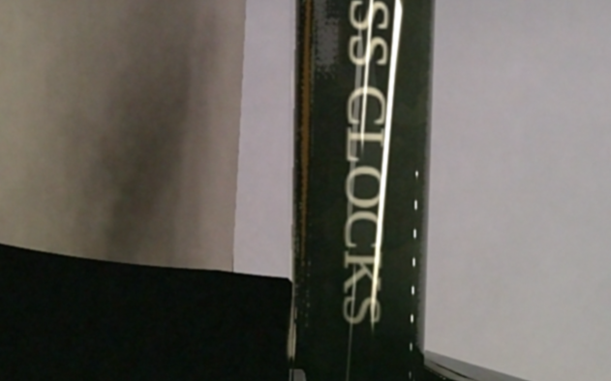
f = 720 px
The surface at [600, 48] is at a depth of forty-nine centimetres.
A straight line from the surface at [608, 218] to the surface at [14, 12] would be thirty-seven centimetres long.
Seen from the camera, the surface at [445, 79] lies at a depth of fifty-one centimetres.
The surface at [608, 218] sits forty-three centimetres from the camera.
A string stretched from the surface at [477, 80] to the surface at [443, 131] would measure five centimetres.
